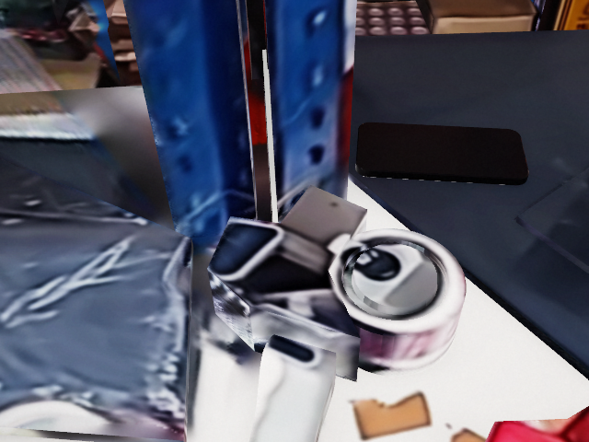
Input: How much farther than pixel <143, 403> is pixel <389, 70> from the camera? (in centimeters) Tell me briefly.
Output: About 29.8 cm further away.
Input: How much farther than the grey tape gun near <293, 313> is the black phone near <473, 160> from the camera? (in centimeters) Tell me briefly.
Output: About 16.6 cm further away.
Input: What's the depth of pixel <124, 340> in this frame? (in centimeters) Tell me briefly.
Output: Pixel <124, 340> sits about 46.7 cm away.
Input: Which is closer to the camera if you compare pixel <552, 107> and pixel <457, 314>? Tell me briefly.
Output: Pixel <457, 314> is closest.
Input: how far away is pixel <285, 293> from the camera in this shot
(in centimeters) Tell me briefly.
Output: Roughly 43.9 cm from the viewpoint.
